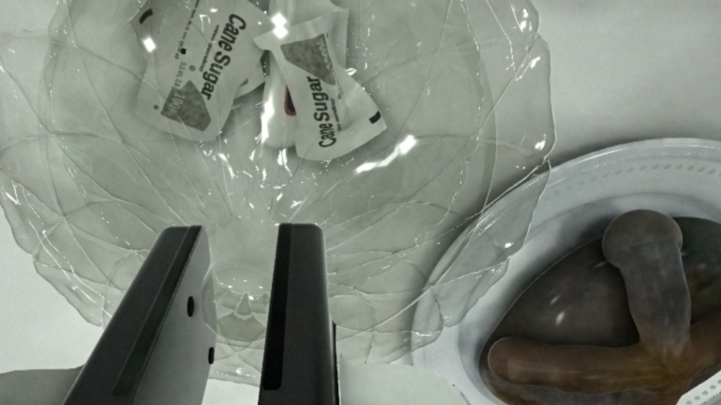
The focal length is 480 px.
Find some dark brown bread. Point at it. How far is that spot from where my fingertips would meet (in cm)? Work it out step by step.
Where the fingertips would meet: pixel (248, 282), depth ≈ 7.5 cm
Dark brown bread: pixel (658, 340), depth ≈ 19.2 cm
Ahead = object depth − fingertip depth = 19.2 − 7.5 = 11.7 cm
Right of the fingertips ≈ 15.0 cm
Down from the fingertips ≈ 3.1 cm
Distance = √(ahead² + right² + down²) = √(11.7² + 15.0² + 3.1²) = 19.3 cm
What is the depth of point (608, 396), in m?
0.23
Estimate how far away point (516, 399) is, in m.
0.24
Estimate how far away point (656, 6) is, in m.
0.17
